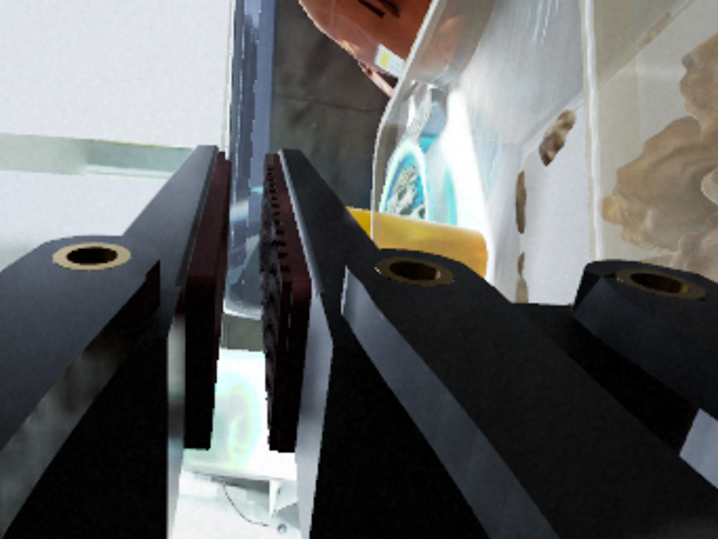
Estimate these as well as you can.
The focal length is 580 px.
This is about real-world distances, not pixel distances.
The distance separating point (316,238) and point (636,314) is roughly 33 millimetres.
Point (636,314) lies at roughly 47 millimetres from the camera.
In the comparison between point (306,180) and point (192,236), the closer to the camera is point (192,236).
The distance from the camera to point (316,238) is 68 millimetres.
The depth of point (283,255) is 65 millimetres.
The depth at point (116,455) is 44 millimetres.
